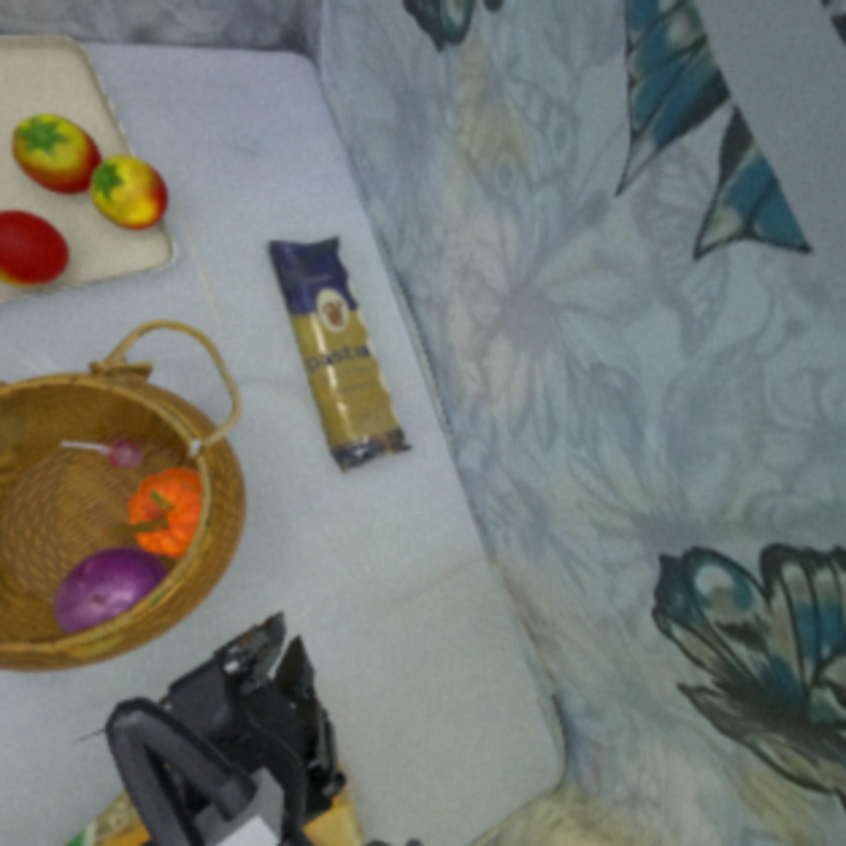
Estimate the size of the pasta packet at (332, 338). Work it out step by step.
Actual size ≈ 28.1 cm
Endpoints: (300, 243), (375, 461)
Apparent size = sqrt((375 - 300)^2 + (461 - 243)^2) = 231 px
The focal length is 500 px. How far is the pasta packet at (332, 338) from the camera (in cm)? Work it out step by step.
Distance = focal length * actual size / apparent size = 500 * 28.1 / 231 = 60.8 cm
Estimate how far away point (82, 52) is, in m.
0.578
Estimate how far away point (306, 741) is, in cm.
24.7
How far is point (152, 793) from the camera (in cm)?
9.5
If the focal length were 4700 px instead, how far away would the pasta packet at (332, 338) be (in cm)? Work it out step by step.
Distance = focal length * actual size / apparent size = 4700 * 28.1 / 231 = 571.7 cm
